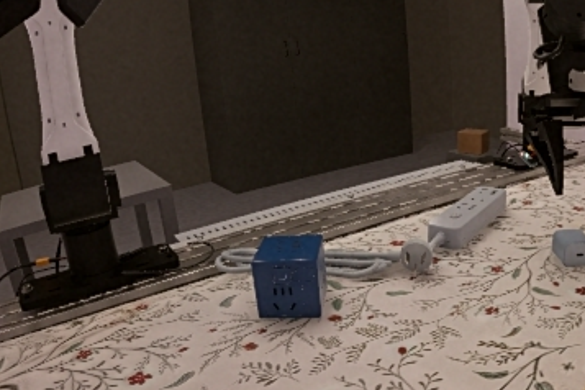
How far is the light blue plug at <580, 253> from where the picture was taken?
About 508 millimeters
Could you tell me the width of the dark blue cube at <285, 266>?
About 69 millimeters
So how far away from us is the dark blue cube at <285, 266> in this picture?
About 455 millimeters
